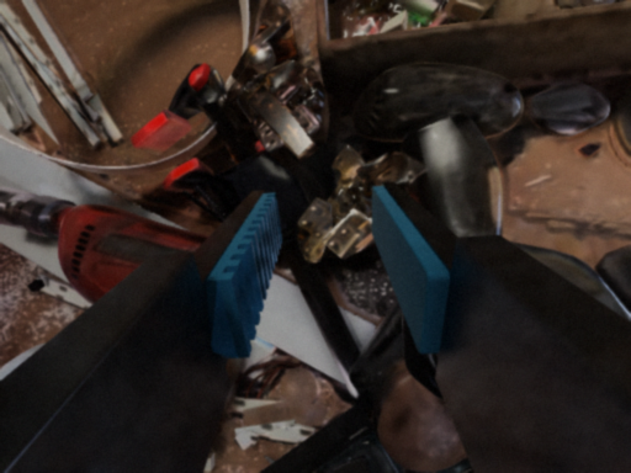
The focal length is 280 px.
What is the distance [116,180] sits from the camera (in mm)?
305

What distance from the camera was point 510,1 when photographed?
22.5cm

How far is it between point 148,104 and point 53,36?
149 millimetres

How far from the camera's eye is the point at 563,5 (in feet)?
0.797

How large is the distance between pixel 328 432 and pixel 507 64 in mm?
320

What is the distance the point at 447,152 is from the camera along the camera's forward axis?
194mm

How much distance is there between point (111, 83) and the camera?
12.58 inches

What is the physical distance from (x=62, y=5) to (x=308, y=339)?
1.586ft

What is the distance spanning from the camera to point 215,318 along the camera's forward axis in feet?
0.140

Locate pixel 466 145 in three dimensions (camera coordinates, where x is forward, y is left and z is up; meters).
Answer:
(0.189, -0.101, 0.060)

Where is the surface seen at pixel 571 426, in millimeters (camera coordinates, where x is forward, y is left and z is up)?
(20, -18, -14)

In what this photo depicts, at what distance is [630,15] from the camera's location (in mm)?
185

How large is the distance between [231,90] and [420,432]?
314mm

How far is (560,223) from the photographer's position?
0.244 meters

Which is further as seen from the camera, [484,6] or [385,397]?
[484,6]

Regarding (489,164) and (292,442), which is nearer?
(489,164)

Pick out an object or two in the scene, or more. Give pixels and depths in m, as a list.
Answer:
- long thin strip (69, 72): 0.320 m

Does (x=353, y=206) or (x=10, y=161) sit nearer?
(x=353, y=206)
